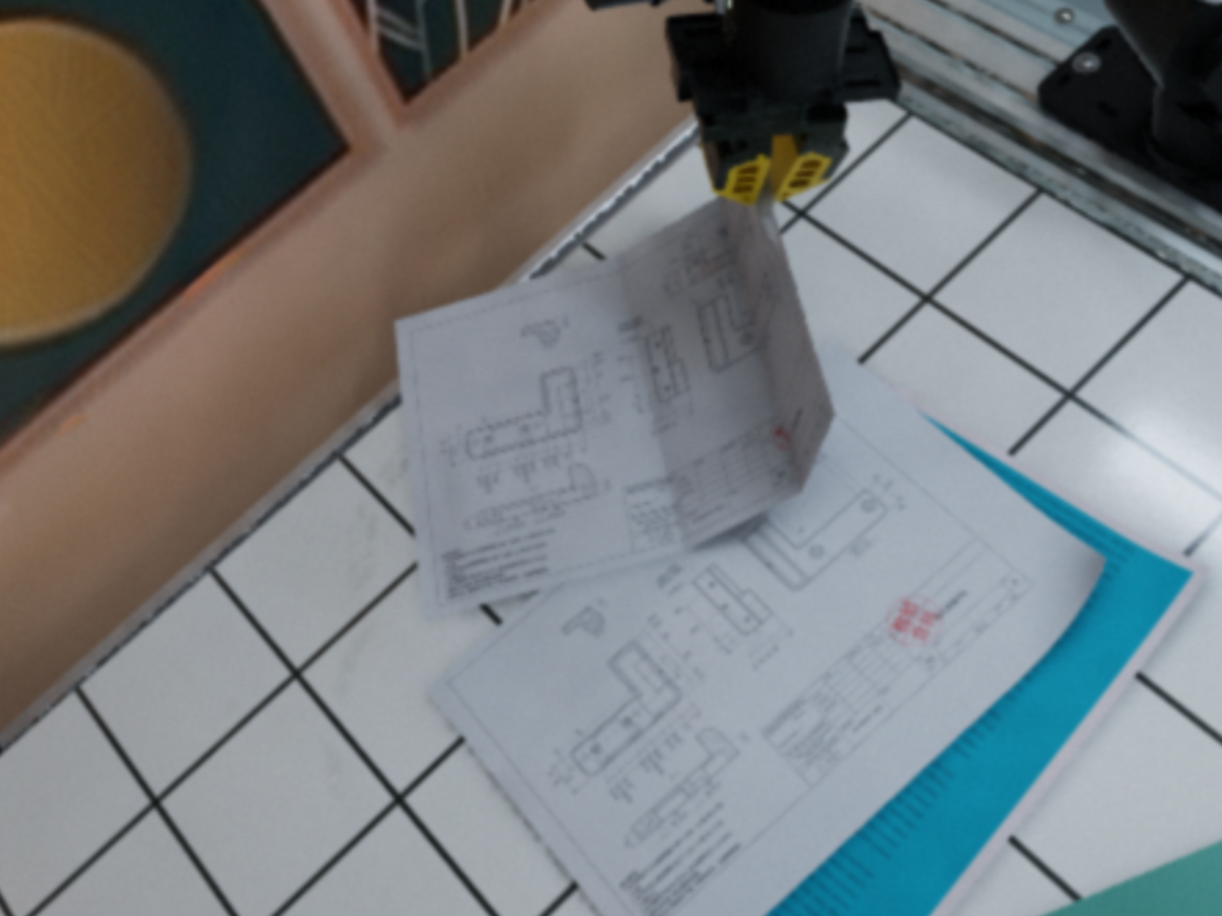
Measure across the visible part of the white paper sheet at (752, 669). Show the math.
Physical size: about 29.7 cm
Edges: (549, 845), (987, 467)
Size in the image = sqrt((987 - 549)^2 + (845 - 467)^2) = 579 px
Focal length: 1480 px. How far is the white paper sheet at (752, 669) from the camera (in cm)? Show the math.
Distance = focal length * physical size / size in the image = 1480 * 29.7 / 579 = 75.9 cm
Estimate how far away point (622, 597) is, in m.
0.792
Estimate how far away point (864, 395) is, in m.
0.816
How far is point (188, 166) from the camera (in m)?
0.783
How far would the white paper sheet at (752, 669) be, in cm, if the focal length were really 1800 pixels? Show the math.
Distance = focal length * physical size / size in the image = 1800 * 29.7 / 579 = 92.3 cm
